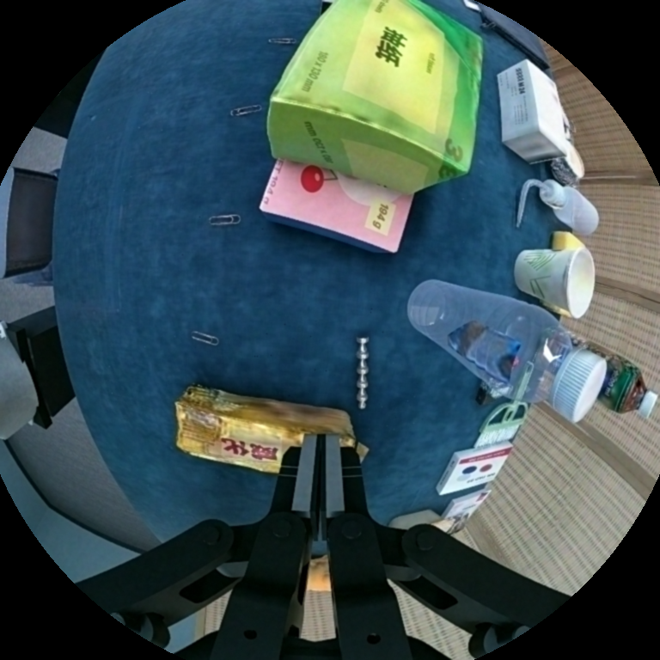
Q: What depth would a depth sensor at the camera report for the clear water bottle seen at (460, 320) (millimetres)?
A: 142 millimeters
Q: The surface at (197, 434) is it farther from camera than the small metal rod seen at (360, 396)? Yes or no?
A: No
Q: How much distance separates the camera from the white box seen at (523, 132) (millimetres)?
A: 146 millimeters
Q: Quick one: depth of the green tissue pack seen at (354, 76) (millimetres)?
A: 66 millimeters
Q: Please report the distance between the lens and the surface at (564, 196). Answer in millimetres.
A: 168 millimeters
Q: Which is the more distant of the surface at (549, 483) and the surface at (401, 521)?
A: The surface at (549, 483)
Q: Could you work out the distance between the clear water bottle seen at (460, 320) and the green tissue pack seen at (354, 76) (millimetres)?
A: 146 millimeters
